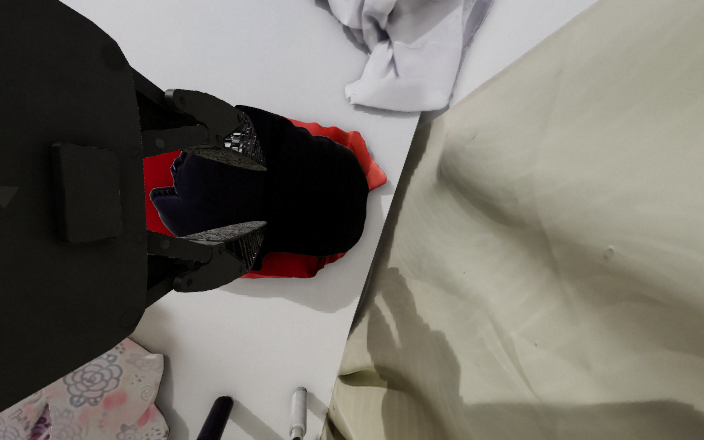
| proximity winner the spot at (644, 129) vs the white thread spool @ (300, 430) | the spot at (644, 129) |
| measured depth of the spot at (412, 380) | 233 millimetres |
| the white thread spool @ (300, 430) ↔ the black thread spool @ (220, 418) distance | 91 millimetres |
| the spot at (263, 249) camera distance | 220 millimetres |
| the spot at (541, 333) → the spot at (263, 249) length | 207 millimetres |
| sensor-to-black thread spool @ (220, 418) distance | 259 millimetres |
| distance from camera to the spot at (541, 333) | 123 millimetres |
| range to the spot at (490, 117) | 199 millimetres |
